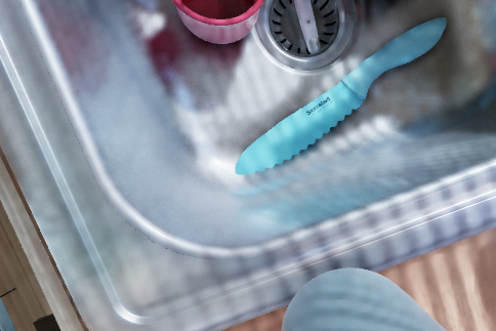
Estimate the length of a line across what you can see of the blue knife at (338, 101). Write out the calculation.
Physical size: about 27.8 cm
Edge pixels: (238, 175), (445, 24)
Size in the image = sqrt((445 - 238)^2 + (175 - 24)^2) = 256 px
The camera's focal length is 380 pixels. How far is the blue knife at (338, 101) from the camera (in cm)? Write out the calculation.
Distance from the camera = focal length * physical size / size in the image = 380 * 27.8 / 256 = 41.3 cm
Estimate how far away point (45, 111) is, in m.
0.217
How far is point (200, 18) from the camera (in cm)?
32.3
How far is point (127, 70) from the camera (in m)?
0.322
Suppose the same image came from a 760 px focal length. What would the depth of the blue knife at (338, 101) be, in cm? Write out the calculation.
Distance from the camera = focal length * physical size / size in the image = 760 * 27.8 / 256 = 82.5 cm
